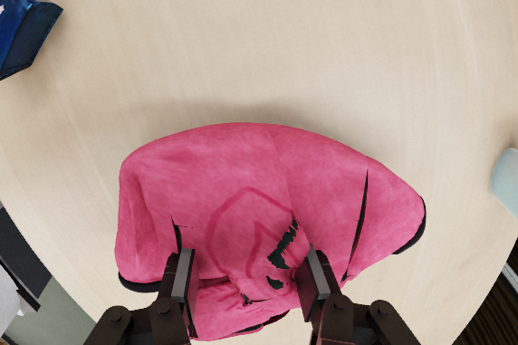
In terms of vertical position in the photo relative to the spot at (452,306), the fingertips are further up.
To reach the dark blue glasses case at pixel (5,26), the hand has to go left.
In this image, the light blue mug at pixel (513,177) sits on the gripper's right.
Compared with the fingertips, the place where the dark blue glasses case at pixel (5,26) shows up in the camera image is higher.
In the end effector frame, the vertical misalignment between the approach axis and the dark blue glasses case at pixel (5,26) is 14.0 cm up.
